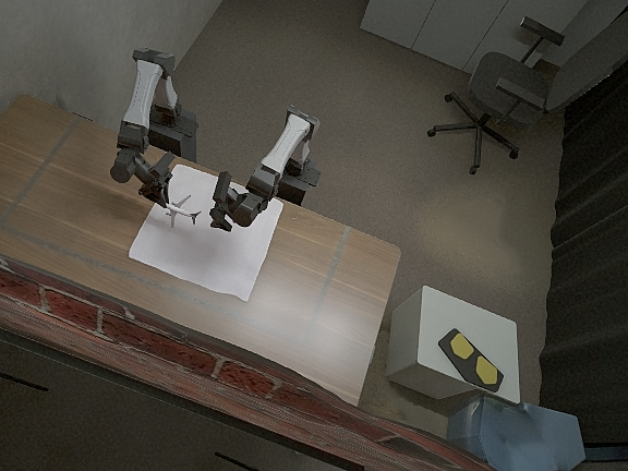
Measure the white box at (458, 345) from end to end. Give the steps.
True size: about 61.0 cm
Endpoints: (389, 338), (517, 351)
Apparent size = sqrt((517 - 389)^2 + (351 - 338)^2) = 129 px
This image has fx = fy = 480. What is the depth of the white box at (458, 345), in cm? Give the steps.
Depth = focal length * true size / apparent size = 480 * 61.0 / 129 = 227.0 cm
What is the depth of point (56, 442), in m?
2.040
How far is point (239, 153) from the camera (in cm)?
284.3
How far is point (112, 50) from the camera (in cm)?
222.0
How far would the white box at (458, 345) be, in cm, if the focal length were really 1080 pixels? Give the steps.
Depth = focal length * true size / apparent size = 1080 * 61.0 / 129 = 510.7 cm
